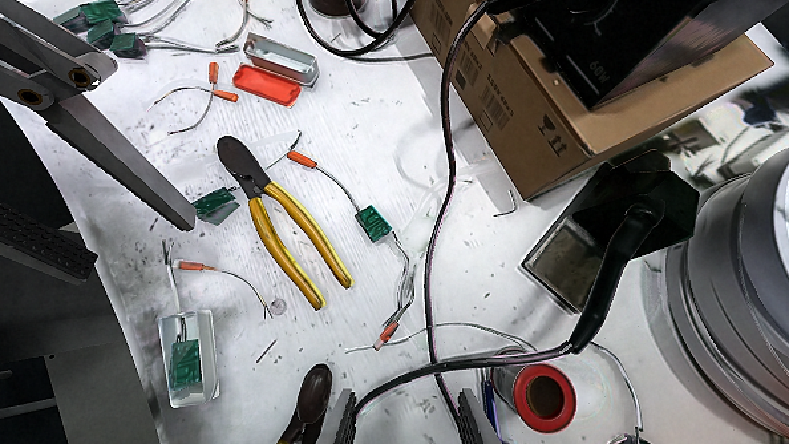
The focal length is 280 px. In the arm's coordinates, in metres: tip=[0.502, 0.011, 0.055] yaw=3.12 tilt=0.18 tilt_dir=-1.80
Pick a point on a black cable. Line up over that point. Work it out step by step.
Black cable: pixel (521, 358)
Going straight down, the gripper lands at: (401, 361)
Gap right in the image ≈ 0.070 m
Gap up in the image ≈ 0.021 m
Image right, in the arm's axes = (cos(yaw), sin(yaw)) = (cos(3.12), sin(3.12)) = (-1.000, 0.022)
Image up, in the arm's axes = (-sin(yaw), cos(yaw)) = (-0.022, -1.000)
Move = gap right * image right + gap up * image up = 0.070 * (-1.000, 0.022) + 0.021 * (-0.022, -1.000) = (-0.070, -0.019) m
New position = tip + move = (0.502, 0.011) + (-0.070, -0.019) = (0.432, -0.008) m
Distance to move = sqrt((-0.070)^2 + (-0.019)^2) = 0.073 m
Lined up already (within 0.02 m)? 0.073 >= 0.02, so no
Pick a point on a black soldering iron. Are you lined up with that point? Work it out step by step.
Black soldering iron: pixel (618, 259)
Going straight down, the gripper lands at: (401, 361)
Gap right in the image ≈ 0.150 m
Gap up in the image ≈ 0.080 m
Image right, in the arm's axes = (cos(yaw), sin(yaw)) = (cos(3.12), sin(3.12)) = (-1.000, 0.022)
Image up, in the arm's axes = (-sin(yaw), cos(yaw)) = (-0.022, -1.000)
Move = gap right * image right + gap up * image up = 0.150 * (-1.000, 0.022) + 0.080 * (-0.022, -1.000) = (-0.152, -0.077) m
New position = tip + move = (0.502, 0.011) + (-0.152, -0.077) = (0.350, -0.066) m
Distance to move = sqrt((-0.152)^2 + (-0.077)^2) = 0.170 m
Lined up (within 0.02 m)? 0.170 >= 0.02, so no
